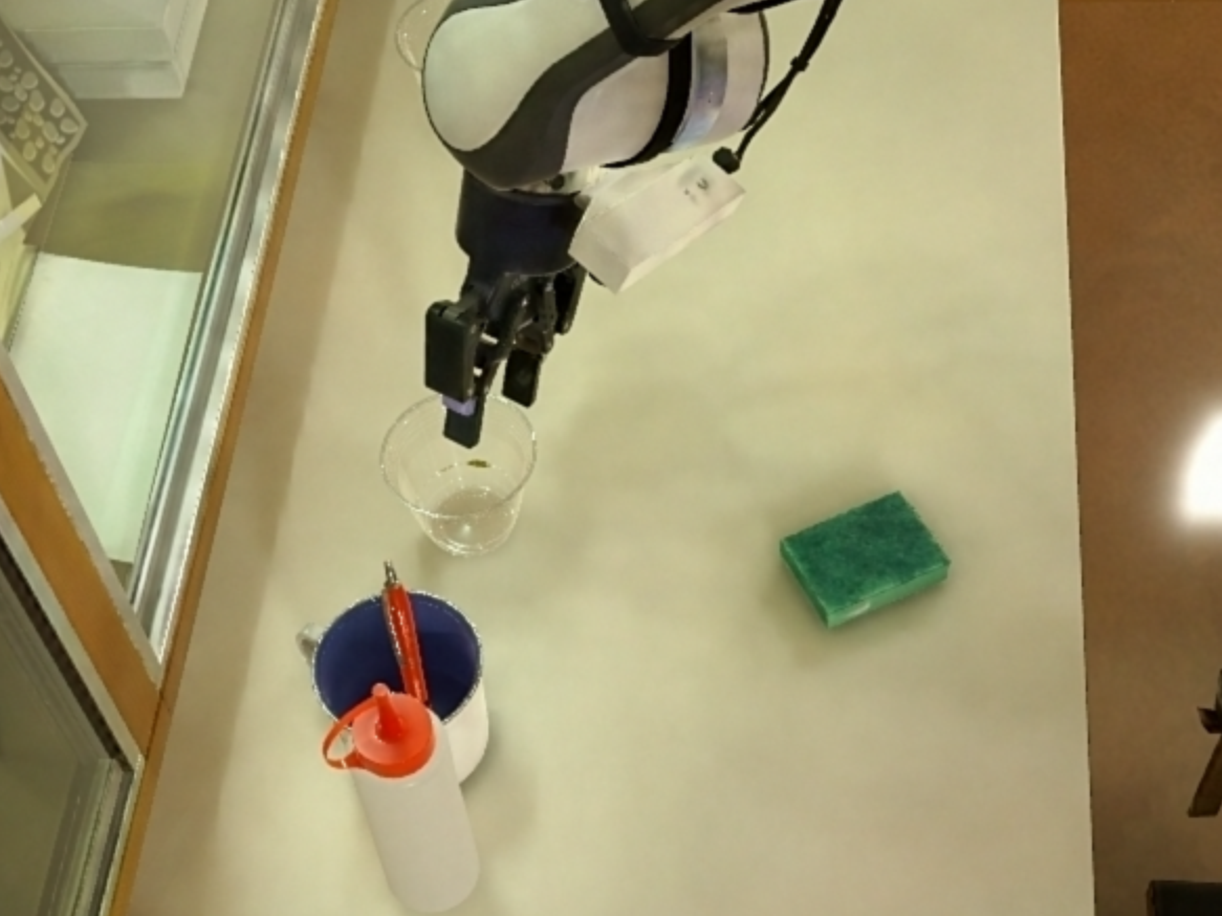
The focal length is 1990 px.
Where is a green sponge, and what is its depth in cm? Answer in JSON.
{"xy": [845, 564], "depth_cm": 118.4}
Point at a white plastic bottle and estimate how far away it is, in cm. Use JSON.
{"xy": [437, 831], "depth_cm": 104.2}
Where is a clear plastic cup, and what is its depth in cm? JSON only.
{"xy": [460, 487], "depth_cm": 127.7}
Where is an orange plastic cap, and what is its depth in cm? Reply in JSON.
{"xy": [378, 728], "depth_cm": 99.4}
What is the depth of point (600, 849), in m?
1.128
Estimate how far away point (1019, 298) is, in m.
1.298
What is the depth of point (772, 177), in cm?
138.6
